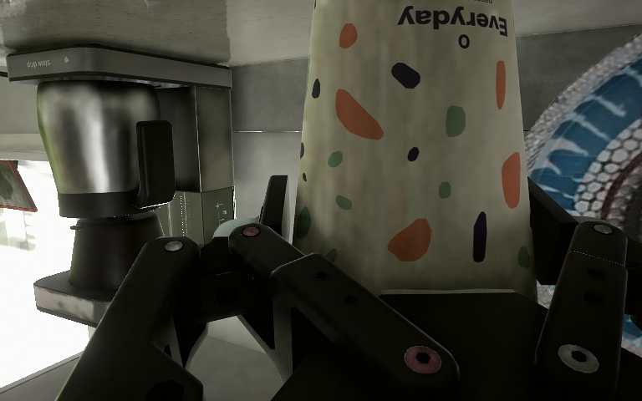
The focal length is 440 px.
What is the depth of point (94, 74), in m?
0.49
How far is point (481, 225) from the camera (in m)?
0.11
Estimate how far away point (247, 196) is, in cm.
76.3
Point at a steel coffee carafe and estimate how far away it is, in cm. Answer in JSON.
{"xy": [94, 154], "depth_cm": 55.2}
